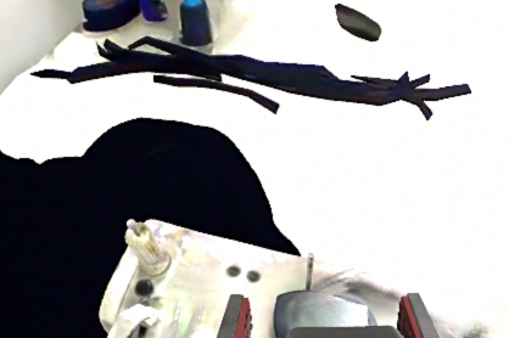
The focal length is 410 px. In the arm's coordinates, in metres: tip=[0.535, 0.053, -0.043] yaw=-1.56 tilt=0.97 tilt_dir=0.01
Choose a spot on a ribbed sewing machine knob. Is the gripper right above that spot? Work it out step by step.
Ribbed sewing machine knob: pixel (154, 264)
Where the gripper would land: (321, 334)
Gap right in the image ~ -0.089 m
Gap up in the image ~ 0.036 m
Image right, in the arm's axes = (cos(yaw), sin(yaw)) = (cos(-1.56), sin(-1.56)) = (0.011, -1.000)
Image up, in the arm's axes = (-sin(yaw), cos(yaw)) = (1.000, 0.011)
Move = gap right * image right + gap up * image up = -0.089 * (0.011, -1.000) + 0.036 * (1.000, 0.011) = (0.035, 0.089) m
Target = tip + move = (0.535, 0.053) + (0.035, 0.089) = (0.570, 0.142) m
Distance to move = sqrt(0.035**2 + 0.089**2) = 0.096 m
Lined up (within 0.02 m)? 0.096 >= 0.02, so no
